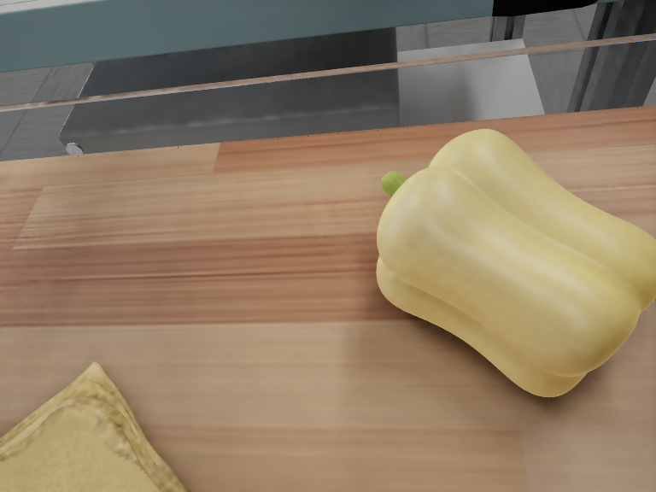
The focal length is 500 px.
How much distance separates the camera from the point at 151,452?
129 mm

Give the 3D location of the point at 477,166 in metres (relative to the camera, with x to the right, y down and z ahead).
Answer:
(0.033, -0.018, 0.112)

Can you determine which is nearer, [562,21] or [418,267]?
[418,267]

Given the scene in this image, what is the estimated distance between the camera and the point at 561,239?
0.106 metres

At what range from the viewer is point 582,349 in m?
0.097

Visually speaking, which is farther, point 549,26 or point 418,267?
point 549,26

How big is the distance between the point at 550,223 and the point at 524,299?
0.018m

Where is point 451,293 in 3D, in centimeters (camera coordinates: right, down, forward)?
(2.7, 1.0, 11.0)

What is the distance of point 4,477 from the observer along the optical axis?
0.128 metres

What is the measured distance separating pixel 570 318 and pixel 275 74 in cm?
47.3

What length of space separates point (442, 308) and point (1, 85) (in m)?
1.458

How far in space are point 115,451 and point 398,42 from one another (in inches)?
43.41

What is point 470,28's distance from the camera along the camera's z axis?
1.080 m

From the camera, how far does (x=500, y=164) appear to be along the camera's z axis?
0.111 m

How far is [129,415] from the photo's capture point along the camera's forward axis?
0.136 metres

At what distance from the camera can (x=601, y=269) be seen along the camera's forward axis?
0.334 feet

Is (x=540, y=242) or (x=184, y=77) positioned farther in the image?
(x=184, y=77)

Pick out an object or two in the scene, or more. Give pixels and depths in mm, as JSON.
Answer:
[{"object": "yellow bell pepper", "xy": [487, 227], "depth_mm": 106}]
